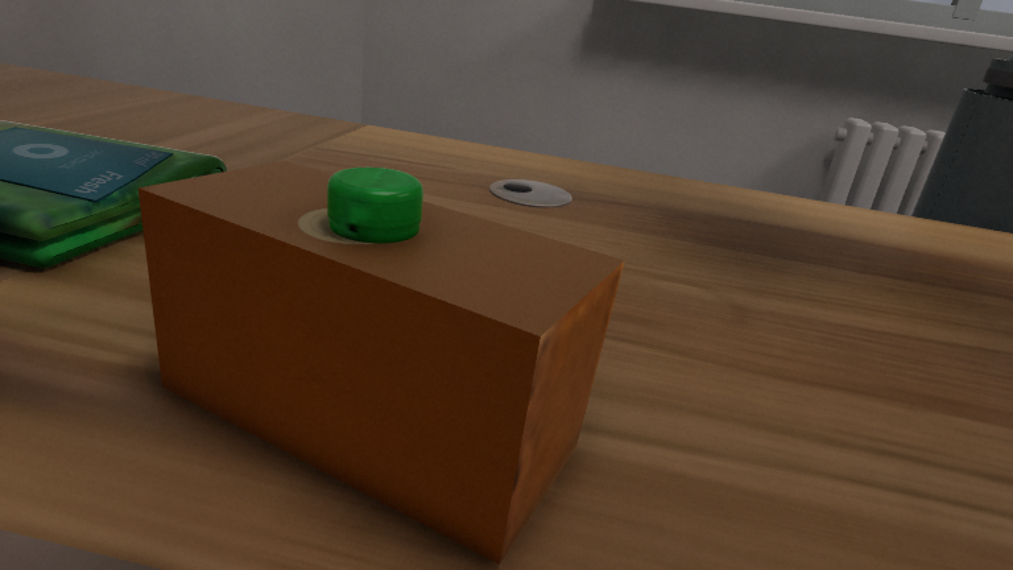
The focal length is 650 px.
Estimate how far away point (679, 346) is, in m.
0.324
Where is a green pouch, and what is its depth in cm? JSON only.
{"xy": [103, 169], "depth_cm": 36.4}
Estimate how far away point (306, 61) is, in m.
1.471
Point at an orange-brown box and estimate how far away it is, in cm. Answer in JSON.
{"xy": [459, 432], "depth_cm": 17.9}
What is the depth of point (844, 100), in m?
1.569
